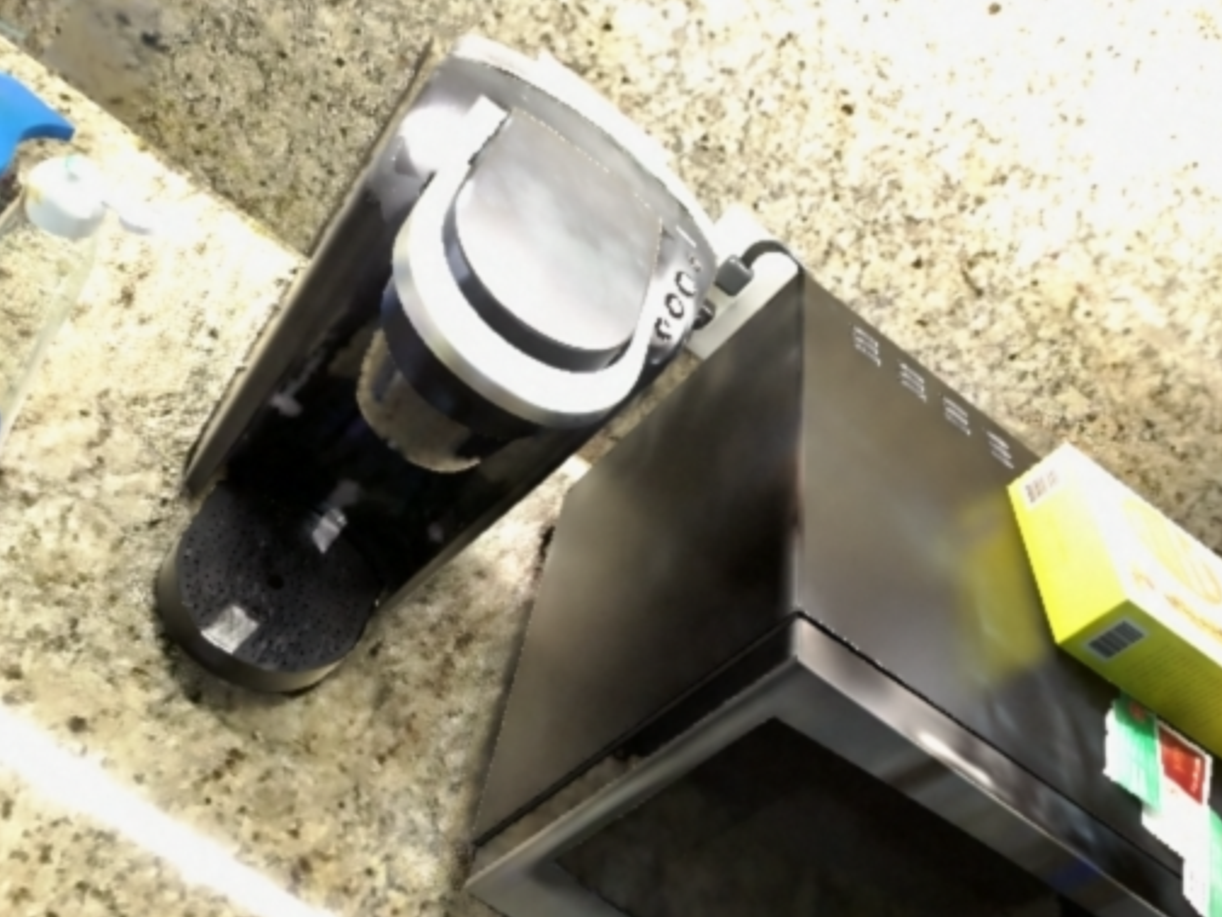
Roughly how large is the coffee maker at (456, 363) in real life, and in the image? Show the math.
Physical span ~ 30.0 cm
Endpoints: (348, 536), (602, 133)
Span in pixels = sqrt((602 - 348)**2 + (536 - 133)**2) = 476 px
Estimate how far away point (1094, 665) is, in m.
0.63
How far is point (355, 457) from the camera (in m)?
0.69
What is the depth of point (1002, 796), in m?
0.50
